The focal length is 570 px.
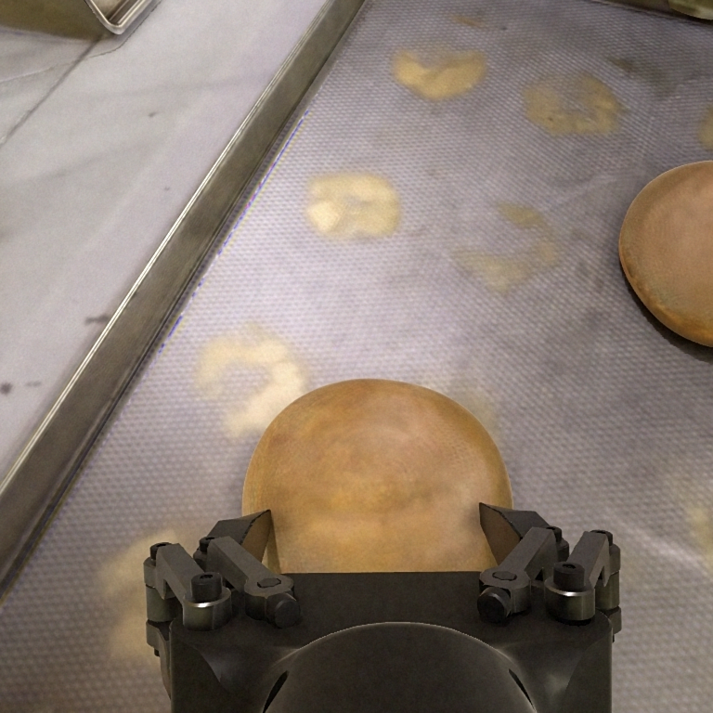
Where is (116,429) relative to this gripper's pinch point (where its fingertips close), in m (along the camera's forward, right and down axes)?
(0.051, -0.129, -0.027)

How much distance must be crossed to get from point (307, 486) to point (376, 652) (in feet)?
0.461

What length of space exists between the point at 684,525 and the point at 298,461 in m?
0.182

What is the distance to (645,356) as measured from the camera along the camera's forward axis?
298 mm

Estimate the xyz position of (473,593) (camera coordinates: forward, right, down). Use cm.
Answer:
(13.2, 2.7, 5.5)

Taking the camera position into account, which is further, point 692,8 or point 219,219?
point 692,8

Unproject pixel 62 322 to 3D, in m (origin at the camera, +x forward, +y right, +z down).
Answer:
(0.314, -0.162, -0.019)

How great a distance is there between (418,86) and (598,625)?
1.160ft

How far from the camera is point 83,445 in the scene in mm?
280

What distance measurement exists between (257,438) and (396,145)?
0.205 metres

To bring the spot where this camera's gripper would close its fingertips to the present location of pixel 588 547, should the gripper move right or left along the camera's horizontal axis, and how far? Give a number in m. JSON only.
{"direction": "right", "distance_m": 0.050}

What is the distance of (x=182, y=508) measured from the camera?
10.66 inches

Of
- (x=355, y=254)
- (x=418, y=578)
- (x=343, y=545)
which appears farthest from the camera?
(x=355, y=254)

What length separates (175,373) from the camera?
0.299 m

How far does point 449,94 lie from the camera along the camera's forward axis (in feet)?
1.237

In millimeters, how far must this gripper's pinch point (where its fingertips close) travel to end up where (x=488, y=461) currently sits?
53

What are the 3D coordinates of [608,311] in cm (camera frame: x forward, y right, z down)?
(30.9, 13.7, -2.4)

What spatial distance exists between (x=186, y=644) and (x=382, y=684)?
5.2cm

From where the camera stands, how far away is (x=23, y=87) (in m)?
0.389

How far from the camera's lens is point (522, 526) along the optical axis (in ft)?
0.593

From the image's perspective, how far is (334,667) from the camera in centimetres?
8.5

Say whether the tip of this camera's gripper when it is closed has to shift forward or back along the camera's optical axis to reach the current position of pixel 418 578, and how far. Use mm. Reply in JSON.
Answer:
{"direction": "back", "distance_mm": 96}

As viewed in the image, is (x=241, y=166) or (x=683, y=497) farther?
(x=241, y=166)

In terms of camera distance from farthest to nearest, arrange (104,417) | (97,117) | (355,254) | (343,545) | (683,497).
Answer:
(97,117) > (355,254) > (104,417) > (683,497) > (343,545)

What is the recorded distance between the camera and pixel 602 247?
0.326 meters

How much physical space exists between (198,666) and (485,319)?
236 millimetres
